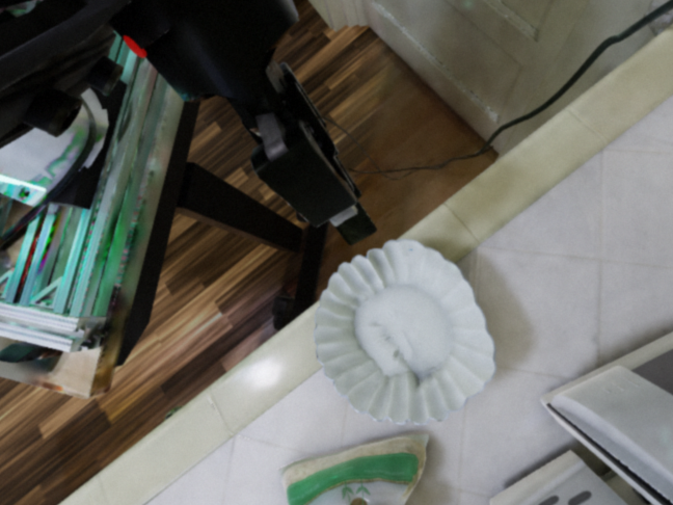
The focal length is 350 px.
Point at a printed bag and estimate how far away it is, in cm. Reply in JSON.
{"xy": [361, 504], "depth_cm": 27.0}
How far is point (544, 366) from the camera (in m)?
0.316
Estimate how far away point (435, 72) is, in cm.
124.7
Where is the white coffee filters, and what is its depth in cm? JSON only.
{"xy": [416, 315], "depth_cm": 30.6}
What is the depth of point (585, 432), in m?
0.214
